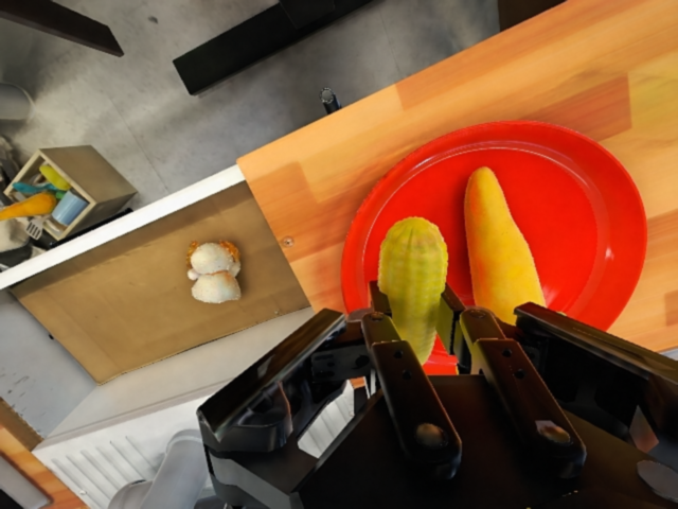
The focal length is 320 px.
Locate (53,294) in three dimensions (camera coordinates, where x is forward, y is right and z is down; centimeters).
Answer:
(34.7, -31.1, 4.3)

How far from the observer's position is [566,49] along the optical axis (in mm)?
171

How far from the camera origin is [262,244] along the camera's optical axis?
0.319 m

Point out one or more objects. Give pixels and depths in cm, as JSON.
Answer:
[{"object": "small white toy", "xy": [220, 280], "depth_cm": 30.0}]

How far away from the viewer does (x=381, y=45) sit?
0.659 metres

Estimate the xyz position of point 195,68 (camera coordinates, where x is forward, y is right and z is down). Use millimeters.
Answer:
(651, -293, -380)

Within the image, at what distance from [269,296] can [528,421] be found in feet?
0.988

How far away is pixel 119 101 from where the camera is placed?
2.332 ft

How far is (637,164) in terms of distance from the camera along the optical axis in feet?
0.626

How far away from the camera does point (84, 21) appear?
0.634ft

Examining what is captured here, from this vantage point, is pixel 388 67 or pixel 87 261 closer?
pixel 87 261

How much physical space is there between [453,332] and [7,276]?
0.334m

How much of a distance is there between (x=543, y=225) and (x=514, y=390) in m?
0.161

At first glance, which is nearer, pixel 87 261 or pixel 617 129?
pixel 617 129

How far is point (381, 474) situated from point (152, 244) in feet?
1.074

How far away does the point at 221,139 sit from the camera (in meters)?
0.735

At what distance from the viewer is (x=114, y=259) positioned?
0.328m

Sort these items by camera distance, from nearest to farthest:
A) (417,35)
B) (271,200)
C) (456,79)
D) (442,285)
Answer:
(442,285) → (456,79) → (271,200) → (417,35)
